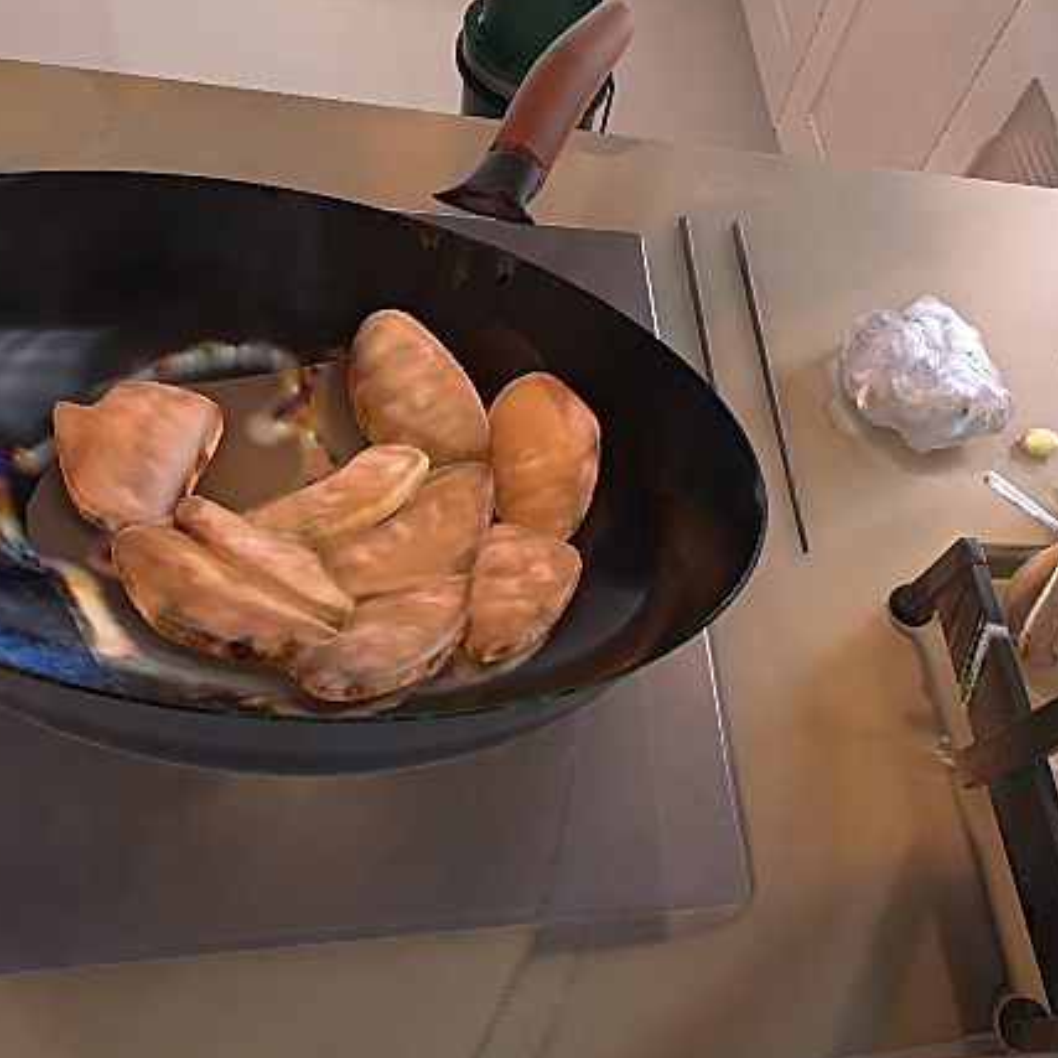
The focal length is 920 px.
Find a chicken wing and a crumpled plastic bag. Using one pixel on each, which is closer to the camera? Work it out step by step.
Chicken wing: pixel (261, 633), depth ≈ 30.8 cm
Crumpled plastic bag: pixel (915, 350), depth ≈ 52.6 cm
Comparison: 30.8 < 52.6
Answer: chicken wing
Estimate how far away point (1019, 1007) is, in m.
0.406
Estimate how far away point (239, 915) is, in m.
0.357
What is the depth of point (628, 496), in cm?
38.1
